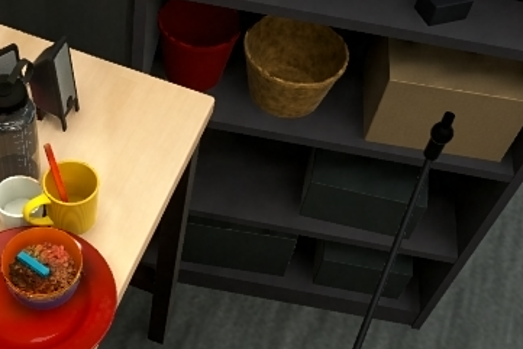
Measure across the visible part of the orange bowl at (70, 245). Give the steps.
Physical size ≈ 12.2 cm
Edge pixels: (1, 262), (82, 262)
Size in the image = 82 - 1 = 81 px
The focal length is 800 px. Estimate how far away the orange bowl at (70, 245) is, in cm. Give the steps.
Distance from the camera = focal length * physical size / size in the image = 800 * 12.2 / 81 = 120.5 cm
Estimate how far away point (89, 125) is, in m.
1.468
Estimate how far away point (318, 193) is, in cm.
205.4
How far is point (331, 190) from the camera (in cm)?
203.4
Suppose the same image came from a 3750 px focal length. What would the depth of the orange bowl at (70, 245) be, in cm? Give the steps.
Distance from the camera = focal length * physical size / size in the image = 3750 * 12.2 / 81 = 564.8 cm
